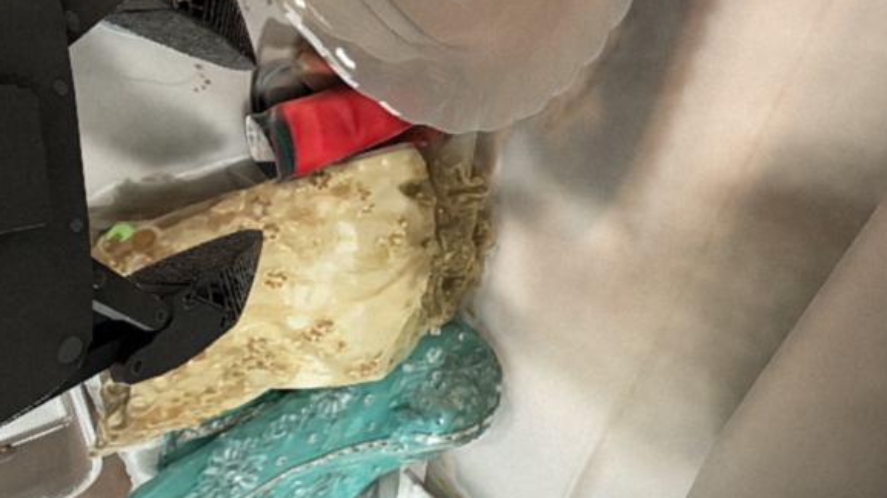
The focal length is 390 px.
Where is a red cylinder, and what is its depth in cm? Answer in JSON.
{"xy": [322, 134], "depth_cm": 23.5}
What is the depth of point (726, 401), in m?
0.296
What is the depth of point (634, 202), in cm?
31.2
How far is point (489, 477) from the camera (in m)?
0.551
